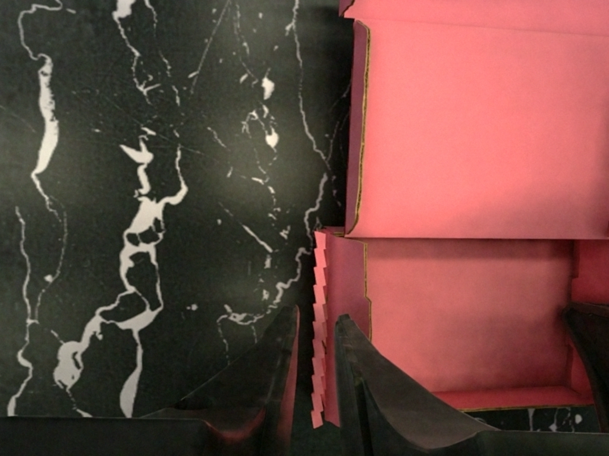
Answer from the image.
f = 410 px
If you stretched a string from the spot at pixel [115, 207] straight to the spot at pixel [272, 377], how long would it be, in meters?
Approximately 0.122 meters
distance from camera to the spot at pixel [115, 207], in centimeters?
Approximately 17.6 centimeters
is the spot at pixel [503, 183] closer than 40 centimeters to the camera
Yes
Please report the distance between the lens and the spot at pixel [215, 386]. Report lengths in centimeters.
Approximately 8.2 centimeters
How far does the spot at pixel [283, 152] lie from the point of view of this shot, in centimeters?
Approximately 18.4 centimeters
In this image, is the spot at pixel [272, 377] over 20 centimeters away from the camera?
No
